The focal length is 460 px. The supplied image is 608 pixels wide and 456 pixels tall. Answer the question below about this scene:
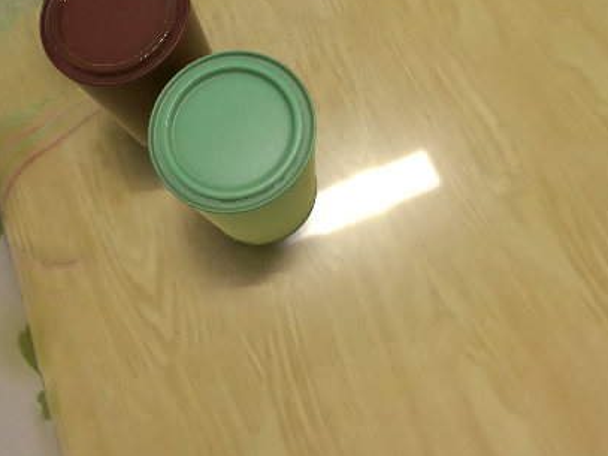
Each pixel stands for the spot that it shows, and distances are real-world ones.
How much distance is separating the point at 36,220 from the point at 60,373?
14.3 cm

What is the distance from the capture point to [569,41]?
1.389ft

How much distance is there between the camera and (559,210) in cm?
39.9

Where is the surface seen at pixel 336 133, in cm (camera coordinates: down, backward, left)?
(-8.5, -41.6, -2.8)

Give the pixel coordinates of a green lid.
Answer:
(227, 132)

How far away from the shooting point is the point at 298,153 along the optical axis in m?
0.27

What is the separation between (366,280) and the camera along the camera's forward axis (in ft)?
1.29

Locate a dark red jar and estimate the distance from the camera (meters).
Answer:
[185,47], 0.297 meters

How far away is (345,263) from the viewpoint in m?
0.40

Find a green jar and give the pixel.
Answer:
(254,220)

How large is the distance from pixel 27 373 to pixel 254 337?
0.20 m

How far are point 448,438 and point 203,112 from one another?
12.11 inches

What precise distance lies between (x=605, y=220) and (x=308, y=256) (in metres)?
0.24

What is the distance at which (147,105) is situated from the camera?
0.32 m

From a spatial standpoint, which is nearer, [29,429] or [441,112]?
[29,429]

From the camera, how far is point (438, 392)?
0.38 meters

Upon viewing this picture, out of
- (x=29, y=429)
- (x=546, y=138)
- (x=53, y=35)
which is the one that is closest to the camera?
(x=53, y=35)

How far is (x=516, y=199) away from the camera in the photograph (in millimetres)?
401

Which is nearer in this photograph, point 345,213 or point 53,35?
point 53,35

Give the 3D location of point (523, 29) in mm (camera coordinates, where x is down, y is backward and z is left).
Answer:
(-176, -427, -193)

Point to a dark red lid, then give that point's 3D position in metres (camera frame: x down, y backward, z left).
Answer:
(99, 0), at (-0.151, -0.292, 0.136)
